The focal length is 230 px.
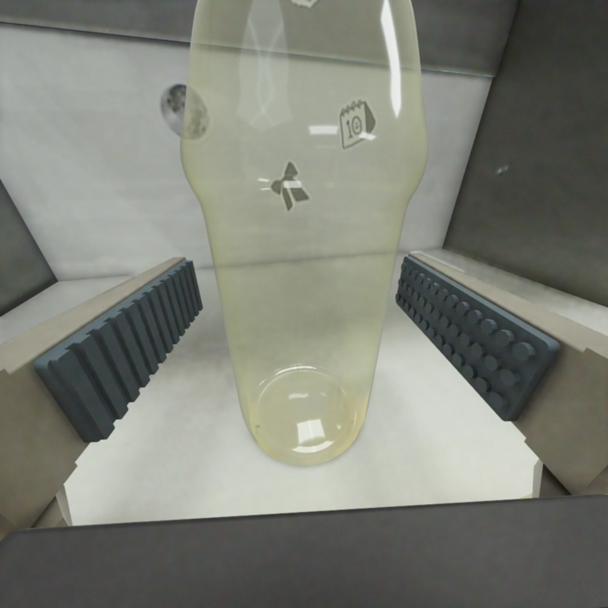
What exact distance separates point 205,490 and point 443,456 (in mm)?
94

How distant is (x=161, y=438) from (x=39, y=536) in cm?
10.6

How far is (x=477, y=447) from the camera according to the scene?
0.323 feet

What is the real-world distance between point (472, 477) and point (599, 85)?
1.045ft

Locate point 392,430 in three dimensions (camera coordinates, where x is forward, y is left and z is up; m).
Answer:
(0.105, -0.040, -0.057)

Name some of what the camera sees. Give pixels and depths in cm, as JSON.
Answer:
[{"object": "clear bottle", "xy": [301, 284], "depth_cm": 5.2}]

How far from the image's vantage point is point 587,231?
207 mm

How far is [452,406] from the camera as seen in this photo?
0.116 m

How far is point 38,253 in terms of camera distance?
232mm

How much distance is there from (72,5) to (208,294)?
0.227 m

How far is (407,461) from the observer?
9.4cm

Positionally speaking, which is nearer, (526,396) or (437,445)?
(526,396)

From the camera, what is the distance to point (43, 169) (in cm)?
20.8

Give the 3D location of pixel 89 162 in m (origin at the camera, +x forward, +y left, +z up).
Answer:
(0.213, 0.196, 0.129)

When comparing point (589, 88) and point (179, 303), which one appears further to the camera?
point (589, 88)

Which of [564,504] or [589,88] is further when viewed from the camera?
[589,88]

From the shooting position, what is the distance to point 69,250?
0.241 metres

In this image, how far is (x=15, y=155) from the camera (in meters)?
0.199
